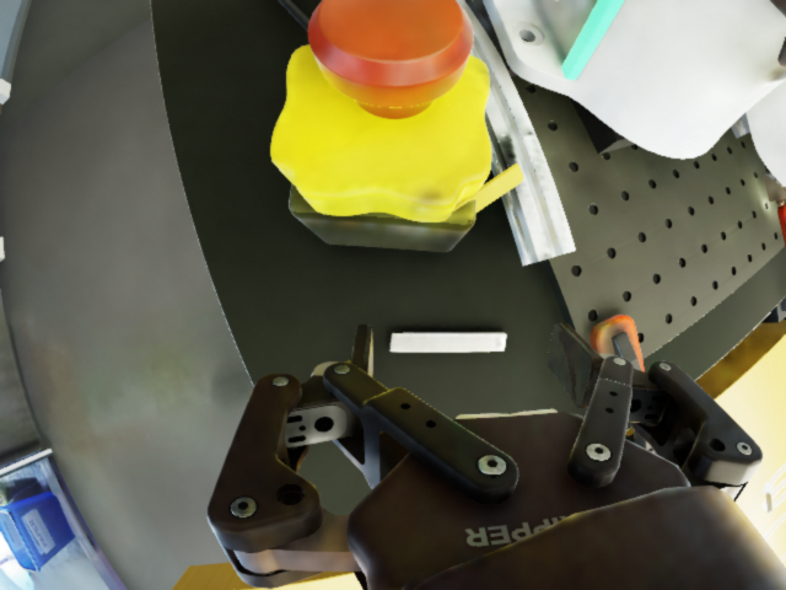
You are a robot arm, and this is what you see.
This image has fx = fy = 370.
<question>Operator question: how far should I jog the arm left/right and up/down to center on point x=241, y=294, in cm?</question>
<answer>11.0 centimetres left, 1.2 centimetres up.</answer>
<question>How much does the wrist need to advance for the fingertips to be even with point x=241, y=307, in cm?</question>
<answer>Roughly 1.9 centimetres.</answer>
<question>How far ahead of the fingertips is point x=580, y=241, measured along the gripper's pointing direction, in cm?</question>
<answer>Roughly 2.1 centimetres.</answer>
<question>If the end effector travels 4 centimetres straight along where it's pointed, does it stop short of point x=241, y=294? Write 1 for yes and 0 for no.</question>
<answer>0</answer>
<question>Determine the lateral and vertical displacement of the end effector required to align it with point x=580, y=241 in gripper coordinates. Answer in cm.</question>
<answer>6.6 centimetres right, 4.1 centimetres up.</answer>
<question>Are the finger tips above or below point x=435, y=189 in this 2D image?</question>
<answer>Below.</answer>
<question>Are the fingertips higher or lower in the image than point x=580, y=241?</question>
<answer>Lower.</answer>
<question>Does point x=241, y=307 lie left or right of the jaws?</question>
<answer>Left.</answer>
